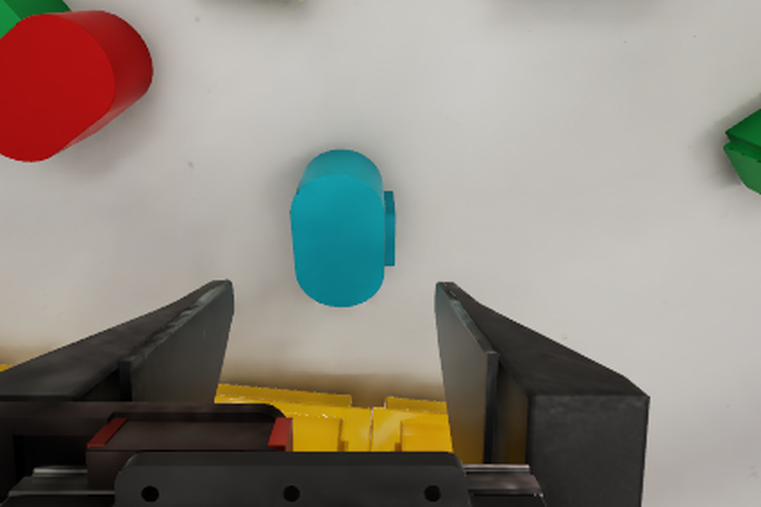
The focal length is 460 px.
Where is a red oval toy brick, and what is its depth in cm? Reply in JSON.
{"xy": [50, 93], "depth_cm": 16.5}
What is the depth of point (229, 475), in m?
0.064
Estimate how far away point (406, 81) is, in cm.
19.3
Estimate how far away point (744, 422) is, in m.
0.277
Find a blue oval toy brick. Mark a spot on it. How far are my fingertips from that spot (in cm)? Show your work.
Where the fingertips would meet: at (334, 321), depth ≈ 16.1 cm
Blue oval toy brick: at (349, 256), depth ≈ 19.3 cm
Ahead = object depth - fingertip depth = 19.3 - 16.1 = 3.2 cm
Right of the fingertips ≈ 0.4 cm
Down from the fingertips ≈ -1.9 cm
Total distance = sqrt(ahead^2 + right^2 + down^2) = sqrt(3.2^2 + 0.4^2 + (-1.9)^2) = 3.7 cm
